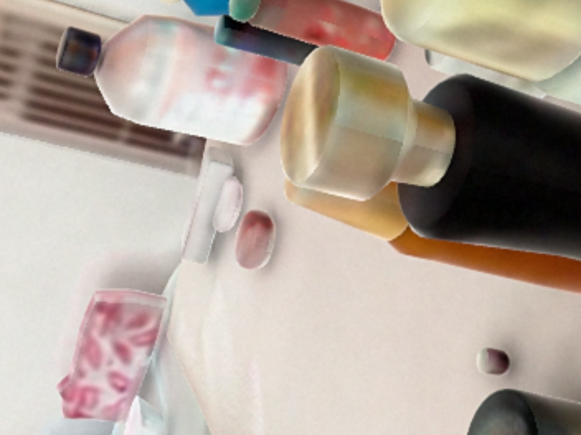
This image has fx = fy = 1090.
> Please identify which of point (474, 132) and the clear bottle near (155, 56) is nearest the camera.
point (474, 132)
> Is point (461, 22) more than 0.5 m from where the picture was taken?
nope
> What's the z-distance of point (50, 81) from the camera in meters? Roughly is fine. Leave out the unit.
0.98
> Is point (497, 361) nearer the camera than point (489, 61) is?
nope
> What depth would a depth sensor at the camera report for point (509, 269) in meters? Roughly is fine. Leave out the unit.
0.37
> Work out how far point (149, 70) is from the camera's viewpoint. (Unit: meters) Roughly is fine. Leave out the unit.
0.78
